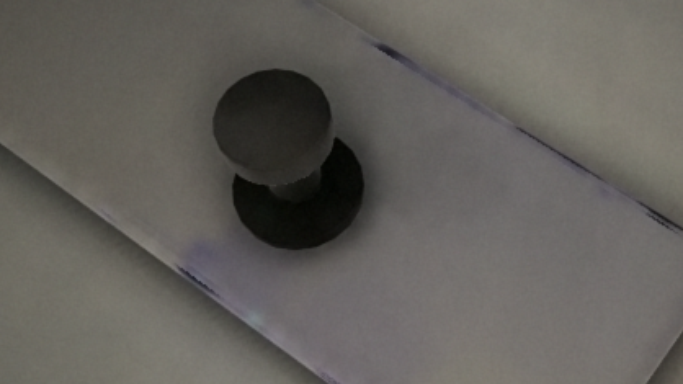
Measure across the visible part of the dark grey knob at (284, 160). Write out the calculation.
True size ~ 2.7 cm
Edges: (242, 76), (325, 243)
Apparent size = sqrt((325 - 242)**2 + (243 - 76)**2) = 186 px
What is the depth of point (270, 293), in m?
0.150
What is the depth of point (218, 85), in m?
0.165
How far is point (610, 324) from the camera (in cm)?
14.8
